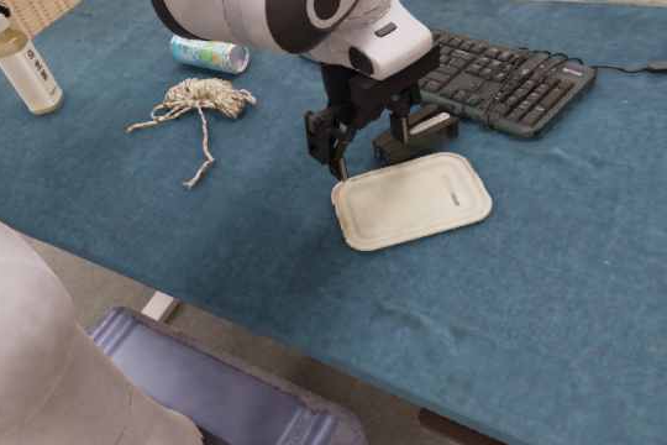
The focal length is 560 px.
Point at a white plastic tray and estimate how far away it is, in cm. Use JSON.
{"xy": [416, 195], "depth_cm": 69.7}
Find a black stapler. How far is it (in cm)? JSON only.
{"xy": [426, 135], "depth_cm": 72.8}
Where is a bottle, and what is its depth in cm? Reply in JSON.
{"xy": [37, 83], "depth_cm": 103.4}
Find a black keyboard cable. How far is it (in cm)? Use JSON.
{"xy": [655, 67], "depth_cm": 73.1}
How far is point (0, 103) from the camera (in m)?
1.160
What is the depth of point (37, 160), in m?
0.979
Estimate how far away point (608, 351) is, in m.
0.515
